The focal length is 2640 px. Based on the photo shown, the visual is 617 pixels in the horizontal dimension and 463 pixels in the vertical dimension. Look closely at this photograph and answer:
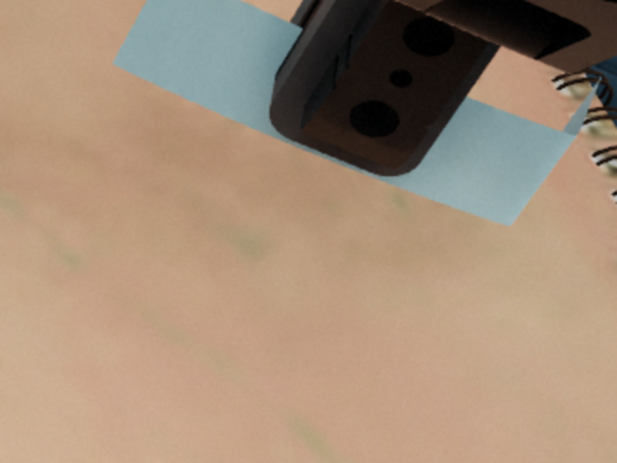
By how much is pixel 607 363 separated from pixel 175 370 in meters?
0.076

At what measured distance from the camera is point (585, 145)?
1.457 ft

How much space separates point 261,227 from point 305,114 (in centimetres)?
5.2

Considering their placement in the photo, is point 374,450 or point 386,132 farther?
point 374,450

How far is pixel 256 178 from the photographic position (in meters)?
0.406

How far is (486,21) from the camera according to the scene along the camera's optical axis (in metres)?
0.306

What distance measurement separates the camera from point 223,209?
39.8cm

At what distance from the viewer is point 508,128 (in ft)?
1.184

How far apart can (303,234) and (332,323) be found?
18 millimetres

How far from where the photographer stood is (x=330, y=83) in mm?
341

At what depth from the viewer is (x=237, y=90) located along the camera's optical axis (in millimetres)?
360

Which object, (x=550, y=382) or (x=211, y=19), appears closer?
(x=211, y=19)

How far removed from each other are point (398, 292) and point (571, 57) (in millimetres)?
102

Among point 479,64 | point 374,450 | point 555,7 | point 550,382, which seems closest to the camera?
point 555,7

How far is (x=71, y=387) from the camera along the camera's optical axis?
1.176ft

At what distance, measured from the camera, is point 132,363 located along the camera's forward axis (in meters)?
0.367

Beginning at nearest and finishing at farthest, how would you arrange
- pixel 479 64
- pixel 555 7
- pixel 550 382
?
pixel 555 7, pixel 479 64, pixel 550 382

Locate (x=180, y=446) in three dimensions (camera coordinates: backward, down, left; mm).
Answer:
(-360, 29, 17)

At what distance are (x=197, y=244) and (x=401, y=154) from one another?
0.054 metres

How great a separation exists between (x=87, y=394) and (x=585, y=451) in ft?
0.265

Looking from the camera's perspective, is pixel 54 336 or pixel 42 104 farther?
pixel 42 104

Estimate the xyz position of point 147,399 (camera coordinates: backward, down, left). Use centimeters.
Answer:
(-36.4, 2.3, 2.2)

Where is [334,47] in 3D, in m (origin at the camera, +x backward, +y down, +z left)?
(-0.344, -0.024, -0.003)
